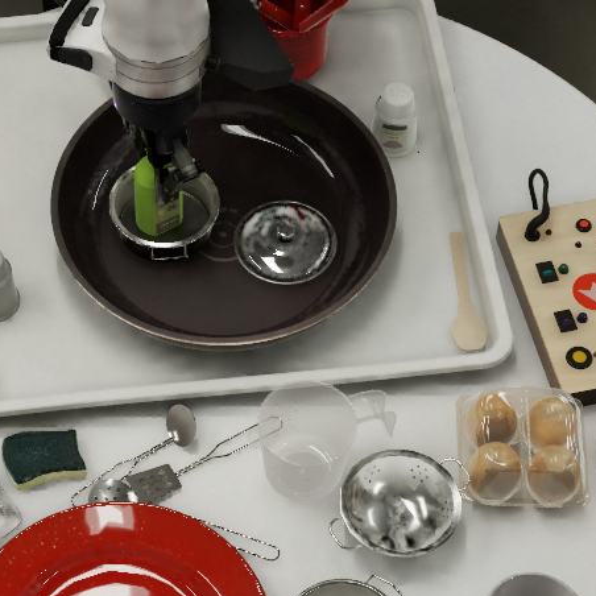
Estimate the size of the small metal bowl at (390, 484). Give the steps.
Actual size ≈ 10.0 cm
Opposite edges: (340, 493), (460, 514)
Apparent size = sqrt((460 - 340)^2 + (514 - 493)^2) = 122 px
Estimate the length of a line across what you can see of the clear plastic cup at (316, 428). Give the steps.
Actual size ≈ 10.3 cm
Opposite edges: (265, 474), (356, 393)
Apparent size = sqrt((356 - 265)^2 + (474 - 393)^2) = 122 px
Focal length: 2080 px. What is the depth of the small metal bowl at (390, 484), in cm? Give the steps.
Distance = focal length * actual size / apparent size = 2080 * 10.0 / 122 = 170.5 cm
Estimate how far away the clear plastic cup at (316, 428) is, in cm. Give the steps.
Distance = focal length * actual size / apparent size = 2080 * 10.3 / 122 = 175.6 cm
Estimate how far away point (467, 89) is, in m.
2.01
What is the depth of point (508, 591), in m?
1.64
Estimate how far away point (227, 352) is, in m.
1.85
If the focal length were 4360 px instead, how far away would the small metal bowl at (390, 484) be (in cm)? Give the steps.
Distance = focal length * actual size / apparent size = 4360 * 10.0 / 122 = 357.4 cm
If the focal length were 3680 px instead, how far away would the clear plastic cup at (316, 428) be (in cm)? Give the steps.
Distance = focal length * actual size / apparent size = 3680 * 10.3 / 122 = 310.7 cm
